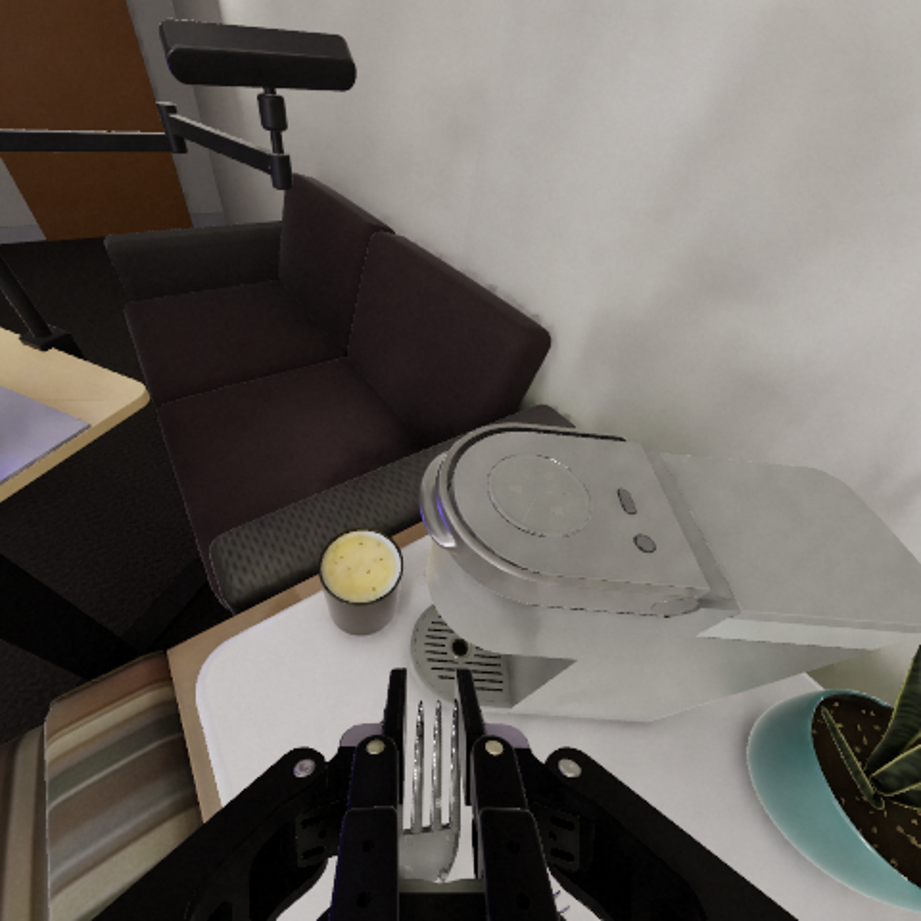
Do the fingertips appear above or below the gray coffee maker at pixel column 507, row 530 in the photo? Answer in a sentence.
In the photo, the fingertips are below the gray coffee maker at pixel column 507, row 530.
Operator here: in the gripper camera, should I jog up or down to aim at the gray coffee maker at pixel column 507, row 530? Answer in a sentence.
That's a move up.
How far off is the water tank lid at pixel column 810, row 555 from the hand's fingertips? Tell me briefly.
Estimated at 23.2 cm.
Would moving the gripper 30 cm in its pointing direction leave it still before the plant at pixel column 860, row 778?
no
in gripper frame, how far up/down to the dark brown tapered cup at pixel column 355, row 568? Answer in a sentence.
You'd move 3.2 cm down.
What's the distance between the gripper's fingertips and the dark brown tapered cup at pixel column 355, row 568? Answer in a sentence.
It's 26.2 cm.
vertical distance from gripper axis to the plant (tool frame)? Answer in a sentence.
I'd say 15.9 cm down.
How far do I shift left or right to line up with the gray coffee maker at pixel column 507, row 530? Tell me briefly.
Around 4.1 cm right.
